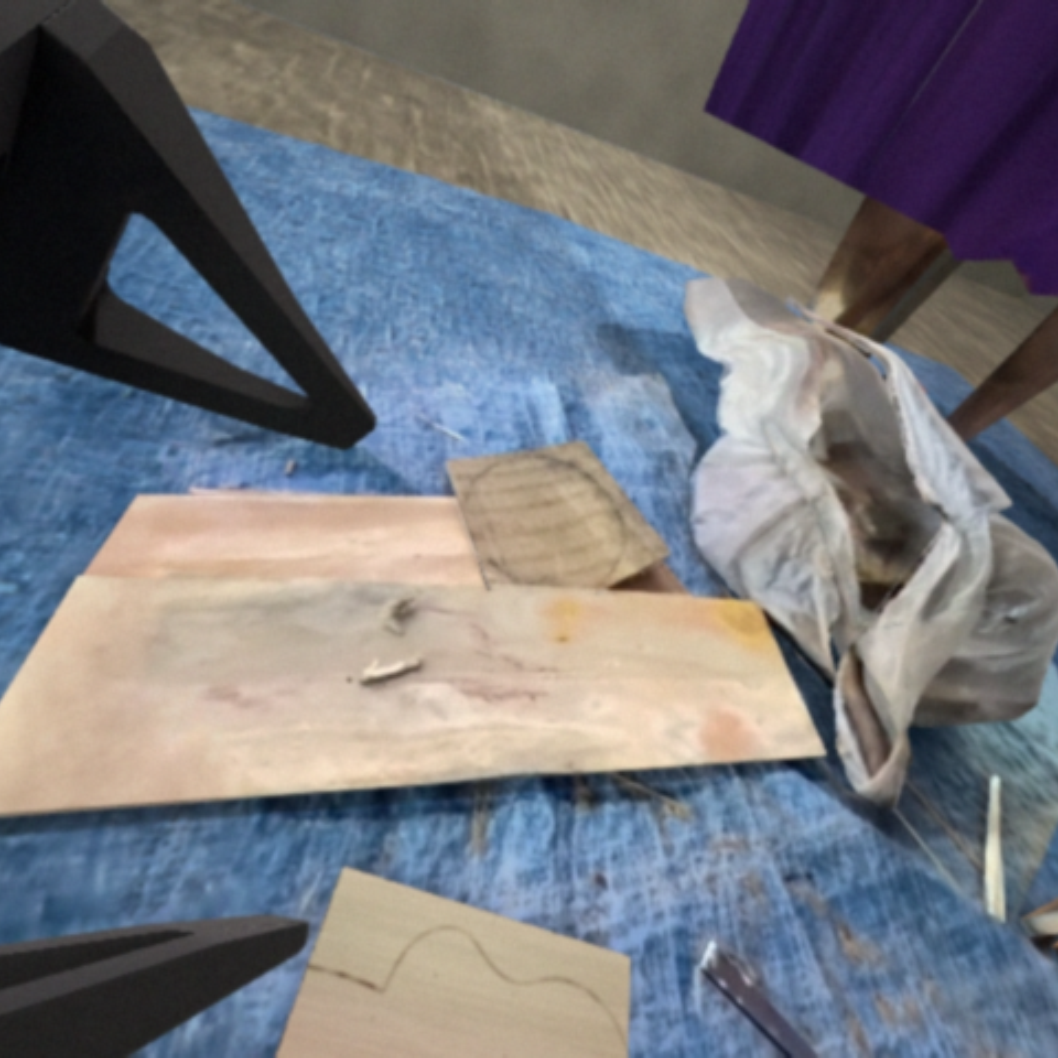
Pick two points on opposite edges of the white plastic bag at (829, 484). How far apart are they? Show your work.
Real span ≈ 59.0 cm
Edge pixels: (695, 280), (986, 722)
Apparent span = √((986 - 695)² + (722 - 280)²) = 529 px
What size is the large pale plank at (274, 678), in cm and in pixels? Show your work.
Real span ≈ 58.1 cm
Edge pixels: (2, 699), (775, 642)
Apparent span = √((775 - 2)² + (699 - 642)²) = 775 px
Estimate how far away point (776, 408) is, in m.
0.54
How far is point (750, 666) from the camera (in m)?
0.46
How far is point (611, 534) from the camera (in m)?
0.52
